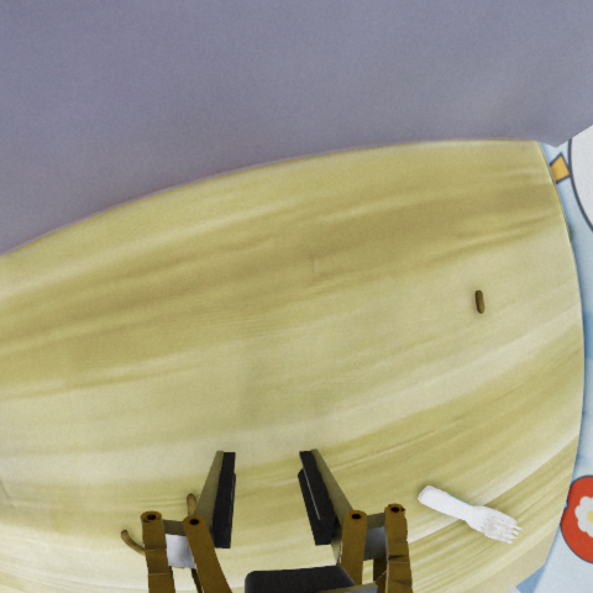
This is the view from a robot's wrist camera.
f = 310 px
In the plane normal to the approach direction, the tool must move to align with the spot at (282,247) by 1.2 cm right and 14.2 cm up.
The gap from the gripper tips to the spot at (36,535) is around 29.1 cm.
I need to move sideways to line up with the spot at (79,425), and the move is 15.1 cm left.
